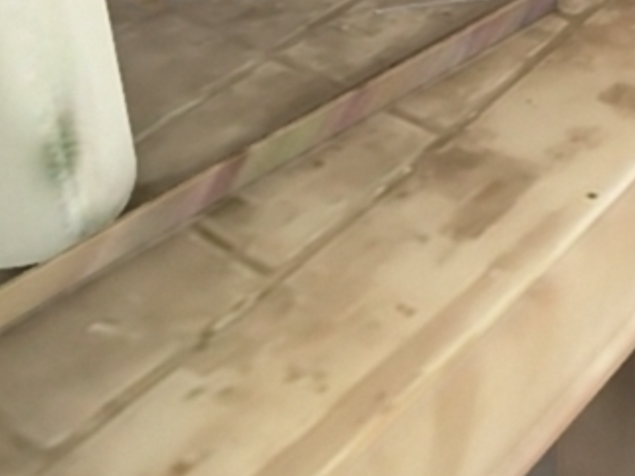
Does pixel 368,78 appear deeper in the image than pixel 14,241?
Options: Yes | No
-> Yes
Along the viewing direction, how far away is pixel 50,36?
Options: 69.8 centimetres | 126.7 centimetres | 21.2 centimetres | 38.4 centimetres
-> 38.4 centimetres
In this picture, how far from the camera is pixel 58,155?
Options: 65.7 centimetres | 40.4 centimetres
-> 40.4 centimetres
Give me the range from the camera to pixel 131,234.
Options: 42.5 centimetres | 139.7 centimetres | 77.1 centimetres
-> 42.5 centimetres
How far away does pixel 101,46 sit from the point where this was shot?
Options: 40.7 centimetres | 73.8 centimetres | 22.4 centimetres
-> 40.7 centimetres
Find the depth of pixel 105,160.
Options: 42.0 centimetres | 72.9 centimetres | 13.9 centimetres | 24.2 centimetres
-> 42.0 centimetres
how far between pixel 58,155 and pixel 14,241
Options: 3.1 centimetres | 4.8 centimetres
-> 3.1 centimetres
